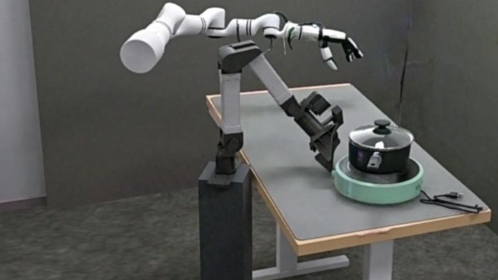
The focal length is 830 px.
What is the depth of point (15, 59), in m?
3.781
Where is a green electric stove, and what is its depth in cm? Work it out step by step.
Location: (353, 186)
Edges: (332, 178), (422, 181)
Apparent size = √((422 - 332)² + (181 - 178)²) = 90 px
True size ≈ 27.4 cm
Depth = focal length × true size / apparent size = 830 × 27.4 / 90 = 252.7 cm
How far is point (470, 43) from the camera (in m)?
3.973
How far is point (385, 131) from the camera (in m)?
2.519
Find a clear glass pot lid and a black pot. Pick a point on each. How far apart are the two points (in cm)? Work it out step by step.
Clear glass pot lid: at (383, 135), depth ≈ 250.7 cm
Black pot: at (382, 161), depth ≈ 246.7 cm
Difference across the image ≈ 7.3 cm
Depth difference = 250.7 - 246.7 = 4.0 cm
Distance = √(difference across the image² + depth difference²) = √(7.3² + 4.0²) = 8.3 cm
